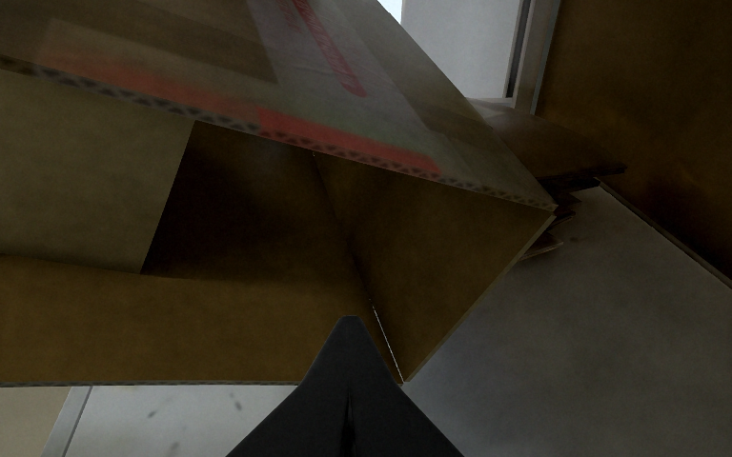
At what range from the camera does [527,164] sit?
419mm

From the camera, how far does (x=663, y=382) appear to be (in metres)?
0.33

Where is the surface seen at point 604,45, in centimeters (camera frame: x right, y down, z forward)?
(29.1, -22.3, 60.9)

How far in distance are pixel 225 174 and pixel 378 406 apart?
181 millimetres

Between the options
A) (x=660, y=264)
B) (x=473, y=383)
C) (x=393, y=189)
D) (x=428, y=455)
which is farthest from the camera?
(x=660, y=264)

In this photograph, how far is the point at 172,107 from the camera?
0.287 ft

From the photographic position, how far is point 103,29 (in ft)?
0.31

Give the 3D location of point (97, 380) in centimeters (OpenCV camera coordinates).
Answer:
(-7.1, 4.0, 13.2)

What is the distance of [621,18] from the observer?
1.888 feet

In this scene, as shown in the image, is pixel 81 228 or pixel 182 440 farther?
pixel 182 440

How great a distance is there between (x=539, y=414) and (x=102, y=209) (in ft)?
0.86

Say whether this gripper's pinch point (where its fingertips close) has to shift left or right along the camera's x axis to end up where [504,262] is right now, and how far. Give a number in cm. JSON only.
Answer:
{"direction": "right", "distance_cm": 4.6}

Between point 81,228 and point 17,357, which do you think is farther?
point 81,228

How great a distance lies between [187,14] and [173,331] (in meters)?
0.09

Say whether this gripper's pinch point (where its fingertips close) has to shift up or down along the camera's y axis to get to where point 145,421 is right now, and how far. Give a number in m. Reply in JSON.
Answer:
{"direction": "down", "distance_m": 0.084}

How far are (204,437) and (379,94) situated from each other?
223 mm

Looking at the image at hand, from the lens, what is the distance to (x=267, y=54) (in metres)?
0.12

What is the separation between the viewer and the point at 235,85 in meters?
0.10

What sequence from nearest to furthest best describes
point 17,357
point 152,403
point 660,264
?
point 17,357 < point 152,403 < point 660,264

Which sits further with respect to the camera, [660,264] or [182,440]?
[660,264]

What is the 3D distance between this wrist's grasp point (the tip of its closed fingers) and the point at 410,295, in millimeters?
77

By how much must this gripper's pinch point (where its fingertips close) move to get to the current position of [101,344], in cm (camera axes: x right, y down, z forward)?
(-7.0, 0.8, 2.7)

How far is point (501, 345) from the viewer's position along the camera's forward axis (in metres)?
0.35

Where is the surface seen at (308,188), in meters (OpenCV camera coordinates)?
(-0.029, -0.021, 0.255)

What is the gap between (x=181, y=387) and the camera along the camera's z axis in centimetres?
30.3

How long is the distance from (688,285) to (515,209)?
1.174 ft

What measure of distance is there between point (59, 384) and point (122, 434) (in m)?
0.17
